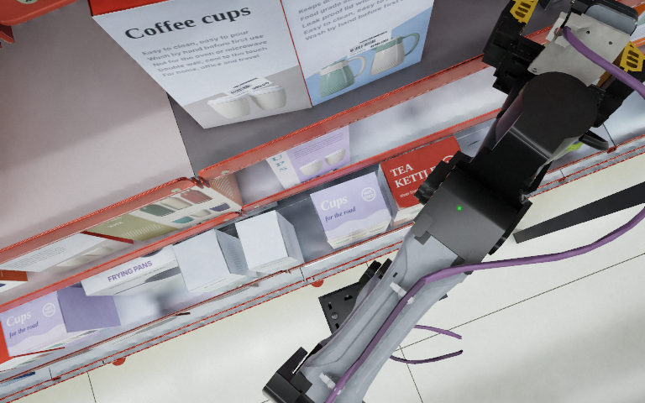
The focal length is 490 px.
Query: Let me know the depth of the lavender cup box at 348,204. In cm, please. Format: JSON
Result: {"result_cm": 97.2}
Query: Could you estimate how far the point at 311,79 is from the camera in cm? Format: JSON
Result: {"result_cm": 54.1}
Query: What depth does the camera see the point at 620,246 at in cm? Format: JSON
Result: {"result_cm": 189.6}
